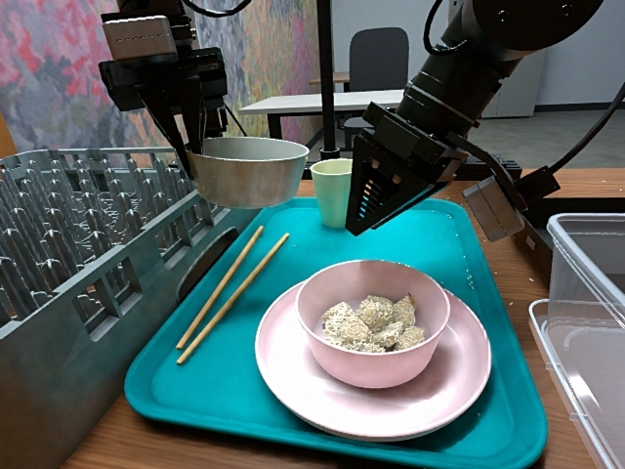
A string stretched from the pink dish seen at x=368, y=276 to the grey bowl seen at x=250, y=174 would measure 143 millimeters.
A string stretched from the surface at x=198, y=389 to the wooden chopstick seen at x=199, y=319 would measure 80 millimeters.
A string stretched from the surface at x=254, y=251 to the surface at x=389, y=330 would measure 237 millimeters.
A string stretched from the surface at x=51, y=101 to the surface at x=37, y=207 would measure 674 millimeters.
